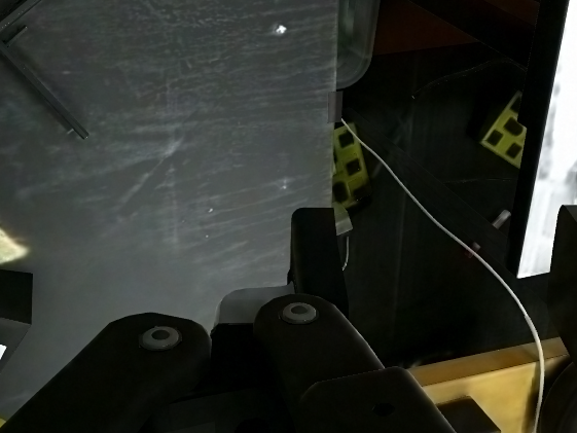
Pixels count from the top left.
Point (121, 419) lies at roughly 10 cm from the camera.
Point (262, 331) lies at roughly 12 cm from the camera.
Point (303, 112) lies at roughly 70 cm from the camera.
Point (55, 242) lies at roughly 67 cm from the camera.
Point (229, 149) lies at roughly 69 cm from the camera.
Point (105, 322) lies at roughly 72 cm from the camera.
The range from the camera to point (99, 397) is 11 cm.
